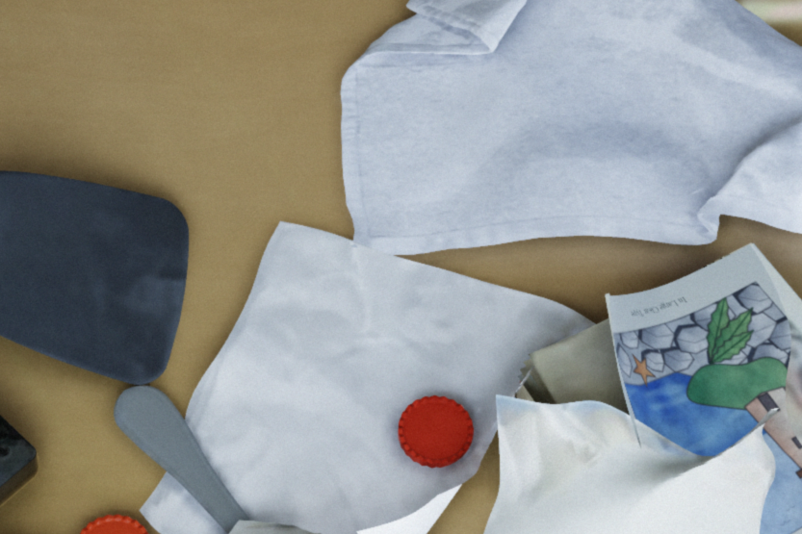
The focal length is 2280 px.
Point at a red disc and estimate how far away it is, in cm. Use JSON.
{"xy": [434, 430], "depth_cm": 96.0}
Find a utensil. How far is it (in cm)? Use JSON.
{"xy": [139, 412], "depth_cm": 96.3}
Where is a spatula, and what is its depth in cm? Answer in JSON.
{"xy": [80, 254], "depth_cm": 98.8}
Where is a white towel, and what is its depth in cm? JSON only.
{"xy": [601, 87], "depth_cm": 105.4}
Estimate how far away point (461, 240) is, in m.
1.01
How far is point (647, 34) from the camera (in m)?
1.06
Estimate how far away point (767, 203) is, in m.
1.01
